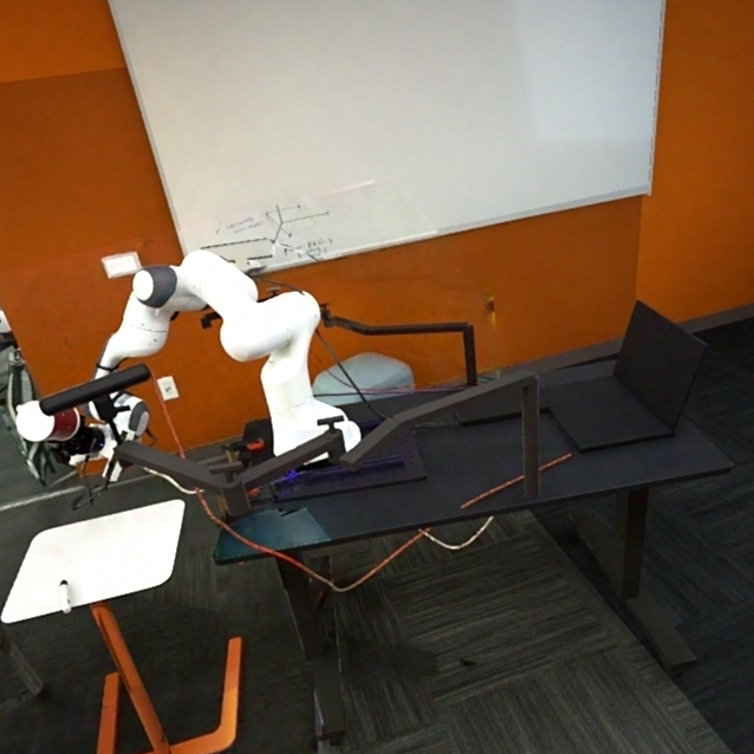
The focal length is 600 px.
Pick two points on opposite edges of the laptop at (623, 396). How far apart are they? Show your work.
Real size ~ 38.7 cm
Opposite edges: (572, 443), (692, 334)
Apparent size = sqrt((692 - 572)**2 + (443 - 334)**2) = 162 px
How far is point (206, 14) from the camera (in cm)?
235.0
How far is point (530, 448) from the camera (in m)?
1.299
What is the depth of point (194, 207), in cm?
263.1
